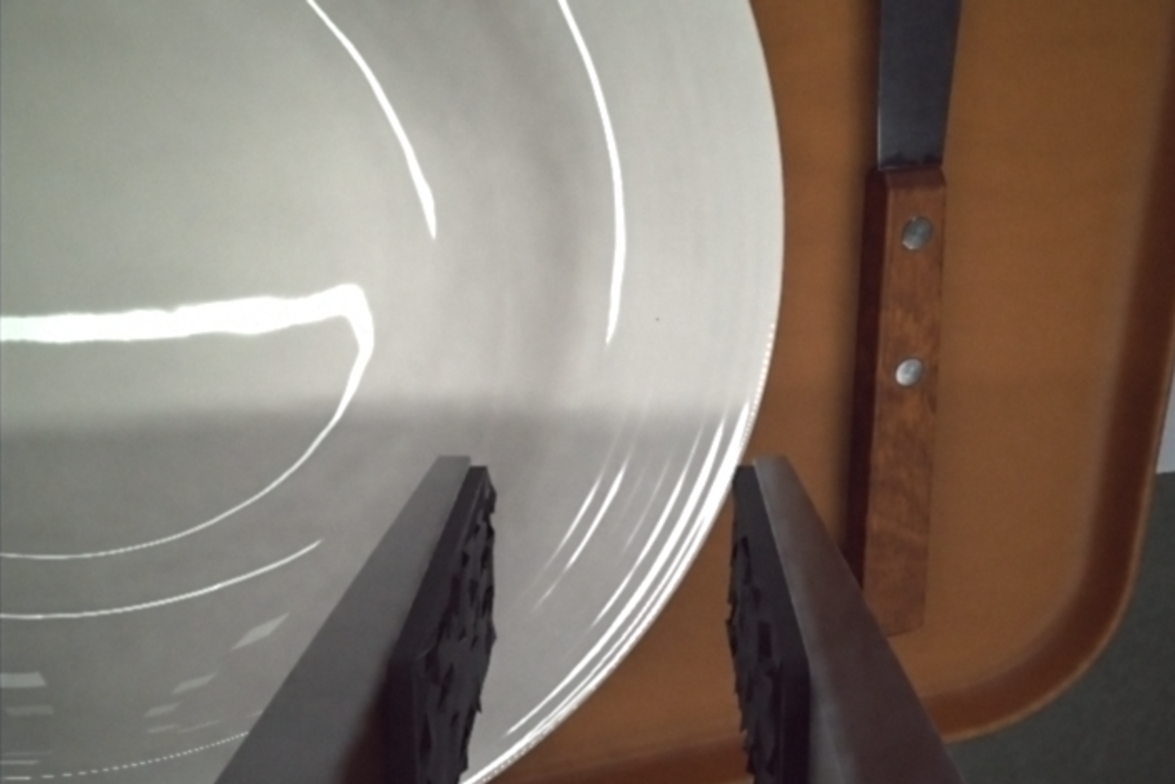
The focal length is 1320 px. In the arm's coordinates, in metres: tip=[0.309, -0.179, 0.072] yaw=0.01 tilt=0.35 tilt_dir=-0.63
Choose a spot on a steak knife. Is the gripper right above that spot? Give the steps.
Steak knife: pixel (910, 291)
Spot straight below the gripper: (500, 330)
Offset right in the image ~ 0.075 m
Offset up in the image ~ -0.005 m, ignoring height (the point only appears above the landing spot because of the viewpoint)
Image right, in the arm's axes = (cos(yaw), sin(yaw)) = (cos(0.01), sin(0.01)) = (1.000, 0.010)
Image up, in the arm's axes = (-sin(yaw), cos(yaw)) = (-0.010, 1.000)
Move = offset right * image right + offset up * image up = 0.075 * (1.000, 0.010) + (-0.005) * (-0.010, 1.000) = (0.075, -0.004) m
Goal = tip + move = (0.309, -0.179) + (0.075, -0.004) = (0.384, -0.183) m
Length of the move = sqrt(0.075**2 + (-0.004)**2) = 0.075 m
Lined up (within 0.02 m)? 0.075 >= 0.02, so no
